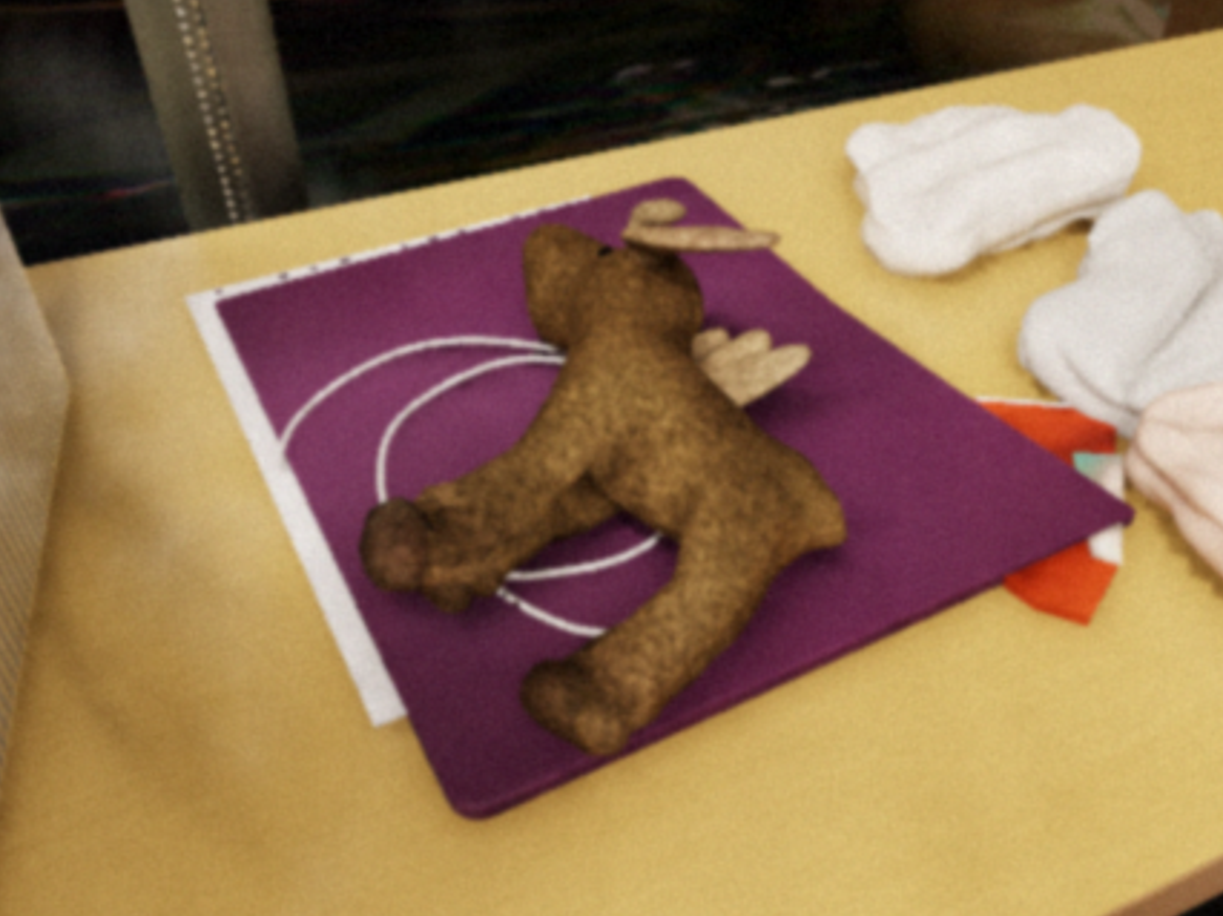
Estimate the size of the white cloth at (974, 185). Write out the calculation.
Real size ≈ 13.9 cm
Opposite edges: (864, 208), (1142, 150)
Size in pixels = √((1142 - 864)² + (208 - 150)²) = 284 px
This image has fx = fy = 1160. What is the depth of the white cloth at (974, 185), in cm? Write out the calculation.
Depth = focal length × real size / size in pixels = 1160 × 13.9 / 284 = 56.8 cm
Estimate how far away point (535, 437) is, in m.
0.369
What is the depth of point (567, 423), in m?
0.370
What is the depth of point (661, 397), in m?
0.373
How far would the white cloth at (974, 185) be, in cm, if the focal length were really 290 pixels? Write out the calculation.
Depth = focal length × real size / size in pixels = 290 × 13.9 / 284 = 14.2 cm
